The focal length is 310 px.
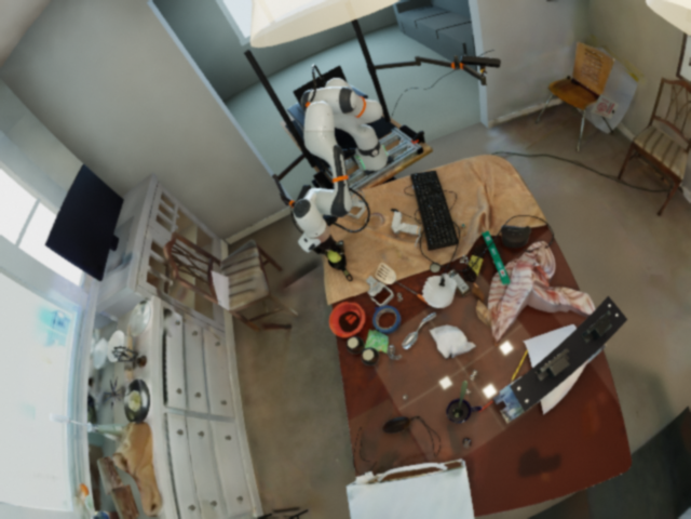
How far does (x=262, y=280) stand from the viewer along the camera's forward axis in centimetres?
194.7

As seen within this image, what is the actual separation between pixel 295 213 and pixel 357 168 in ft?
2.64

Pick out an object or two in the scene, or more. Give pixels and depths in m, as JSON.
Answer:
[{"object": "red striped cloth", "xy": [547, 298], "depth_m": 0.945}, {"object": "chair", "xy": [254, 289], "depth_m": 1.920}, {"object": "red bowl", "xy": [350, 323], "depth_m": 1.228}]

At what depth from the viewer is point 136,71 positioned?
4.631 ft

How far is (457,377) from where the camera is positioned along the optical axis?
100.0 centimetres

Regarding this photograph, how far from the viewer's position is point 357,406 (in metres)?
1.07

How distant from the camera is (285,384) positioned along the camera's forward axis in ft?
6.64

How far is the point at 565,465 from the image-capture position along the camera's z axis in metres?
0.70

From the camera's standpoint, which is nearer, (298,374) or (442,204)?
(442,204)

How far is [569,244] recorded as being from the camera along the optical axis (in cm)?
180.1

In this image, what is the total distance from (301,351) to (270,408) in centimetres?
46.9

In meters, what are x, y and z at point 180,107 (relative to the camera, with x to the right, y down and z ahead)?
(-1.119, -1.031, 1.734)

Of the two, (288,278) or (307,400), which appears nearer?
(307,400)

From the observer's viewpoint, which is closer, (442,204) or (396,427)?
(396,427)

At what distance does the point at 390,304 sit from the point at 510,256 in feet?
1.75

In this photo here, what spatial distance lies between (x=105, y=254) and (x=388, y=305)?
1.69 metres

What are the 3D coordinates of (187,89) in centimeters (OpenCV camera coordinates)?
(-104.1, -111.9, 165.0)

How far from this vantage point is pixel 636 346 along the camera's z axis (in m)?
1.30
